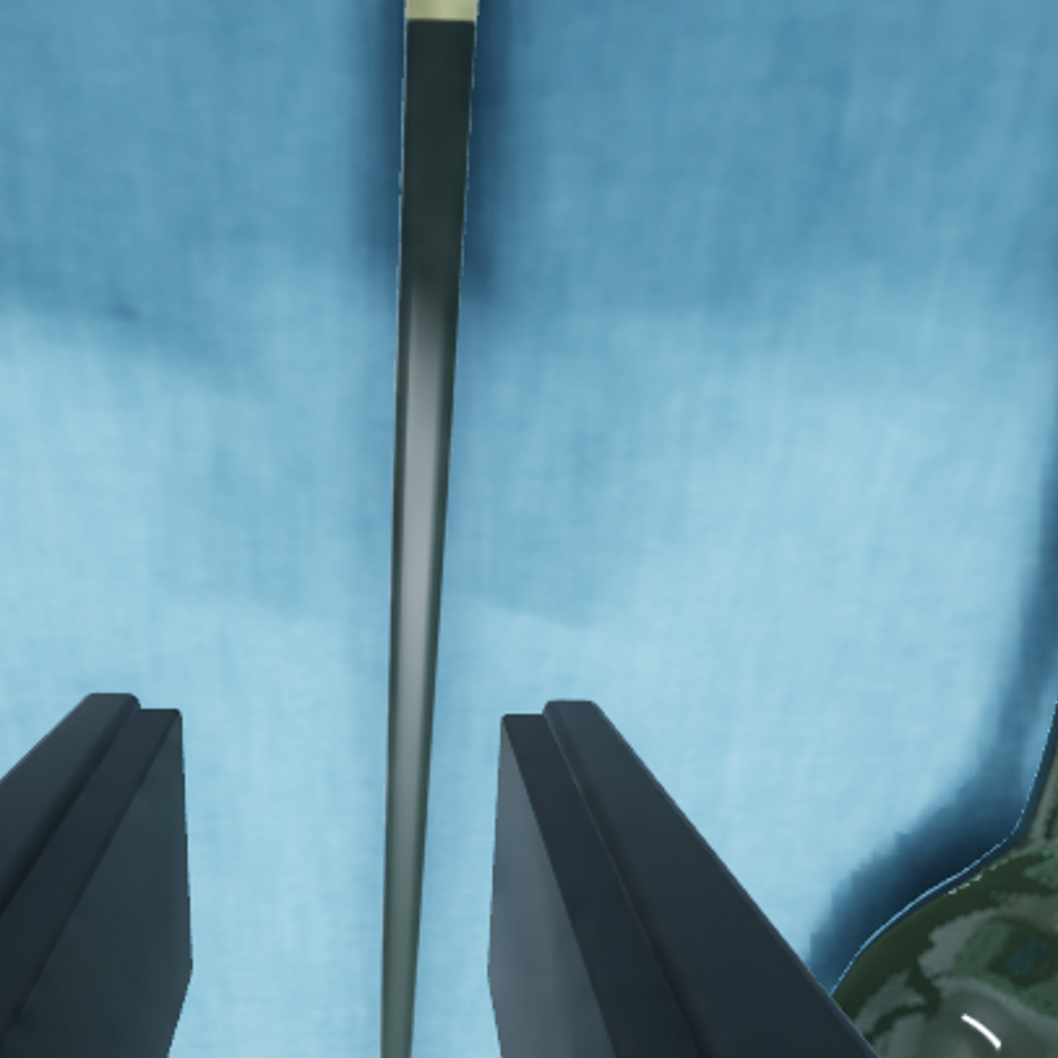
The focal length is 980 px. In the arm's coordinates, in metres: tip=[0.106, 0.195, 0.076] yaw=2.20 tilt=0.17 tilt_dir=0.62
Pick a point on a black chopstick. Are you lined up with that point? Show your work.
Black chopstick: pixel (426, 155)
Spot straight below the gripper: (354, 626)
Gap right in the image ~ 0.006 m
Gap up in the image ~ 0.047 m
Image right, in the arm's axes = (cos(yaw), sin(yaw)) = (cos(2.20), sin(2.20)) = (-0.589, 0.808)
Image up, in the arm's axes = (-sin(yaw), cos(yaw)) = (-0.808, -0.589)
Move = gap right * image right + gap up * image up = 0.006 * (-0.589, 0.808) + 0.047 * (-0.808, -0.589) = (-0.042, -0.023) m
Target = tip + move = (0.106, 0.195) + (-0.042, -0.023) = (0.064, 0.172) m
Distance to move = sqrt((-0.042)**2 + (-0.023)**2) = 0.048 m
Lined up (within 0.02 m)? 0.048 >= 0.02, so no
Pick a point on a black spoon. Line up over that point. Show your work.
Black spoon: pixel (962, 1048)
Spot straight below the gripper: (354, 626)
Gap right in the image ~ 0.082 m
Gap up in the image ~ -0.059 m
Image right, in the arm's axes = (cos(yaw), sin(yaw)) = (cos(2.20), sin(2.20)) = (-0.589, 0.808)
Image up, in the arm's axes = (-sin(yaw), cos(yaw)) = (-0.808, -0.589)
Move = gap right * image right + gap up * image up = 0.082 * (-0.589, 0.808) + (-0.059) * (-0.808, -0.589) = (-0.001, 0.101) m
Target = tip + move = (0.106, 0.195) + (-0.001, 0.101) = (0.105, 0.296) m
Distance to move = sqrt((-0.001)**2 + 0.101**2) = 0.101 m
Lined up to begin with (within 0.02 m)? 0.101 >= 0.02, so no
